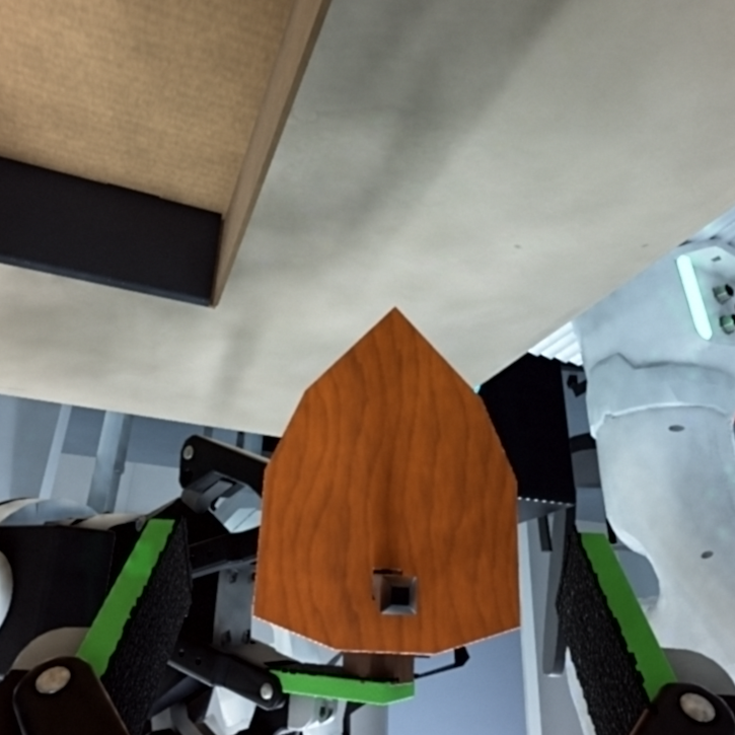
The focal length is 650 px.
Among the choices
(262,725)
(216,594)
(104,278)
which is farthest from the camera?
(104,278)

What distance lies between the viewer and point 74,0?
0.766 feet

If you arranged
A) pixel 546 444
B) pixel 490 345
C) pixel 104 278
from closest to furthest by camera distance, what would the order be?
pixel 104 278 < pixel 490 345 < pixel 546 444

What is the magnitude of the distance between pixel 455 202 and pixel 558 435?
4.259ft

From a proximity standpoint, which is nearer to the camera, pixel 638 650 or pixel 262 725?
pixel 638 650

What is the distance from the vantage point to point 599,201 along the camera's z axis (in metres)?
0.326

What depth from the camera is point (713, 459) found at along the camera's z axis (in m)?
0.509

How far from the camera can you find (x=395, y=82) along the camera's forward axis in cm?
26.5

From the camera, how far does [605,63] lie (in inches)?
9.99

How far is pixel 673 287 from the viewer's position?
558 mm

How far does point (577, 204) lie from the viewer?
32.9 centimetres

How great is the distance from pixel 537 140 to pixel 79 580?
263 mm

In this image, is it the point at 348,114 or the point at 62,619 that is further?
the point at 348,114

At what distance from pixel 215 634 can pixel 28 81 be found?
0.233 metres

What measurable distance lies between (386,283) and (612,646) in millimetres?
304

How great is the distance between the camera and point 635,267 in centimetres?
37.7

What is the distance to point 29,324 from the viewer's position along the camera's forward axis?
466mm

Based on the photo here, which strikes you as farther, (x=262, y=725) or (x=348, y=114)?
(x=348, y=114)

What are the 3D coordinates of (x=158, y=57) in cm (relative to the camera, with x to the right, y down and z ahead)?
(-8.1, -12.1, 25.4)

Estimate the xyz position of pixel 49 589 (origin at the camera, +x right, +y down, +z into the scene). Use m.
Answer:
(-0.115, 0.080, 0.235)

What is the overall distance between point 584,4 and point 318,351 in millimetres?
304

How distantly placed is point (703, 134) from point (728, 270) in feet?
1.129

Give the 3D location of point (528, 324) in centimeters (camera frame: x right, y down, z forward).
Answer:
(10.9, -2.9, 44.2)
